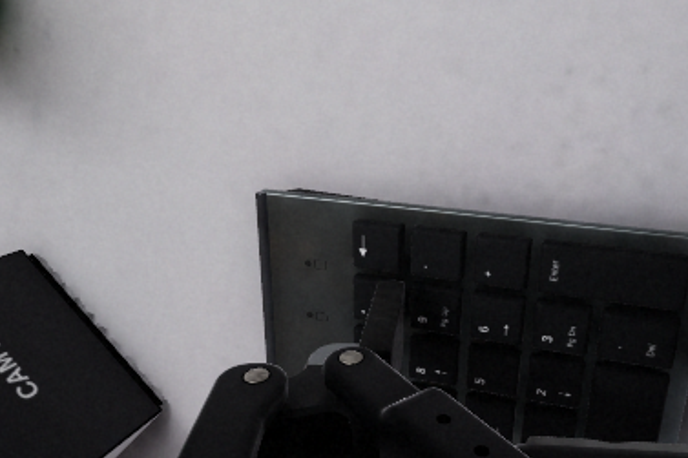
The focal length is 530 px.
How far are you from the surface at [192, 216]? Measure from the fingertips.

approx. 139 mm

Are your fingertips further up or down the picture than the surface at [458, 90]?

down

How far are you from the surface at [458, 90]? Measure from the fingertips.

approx. 71 mm

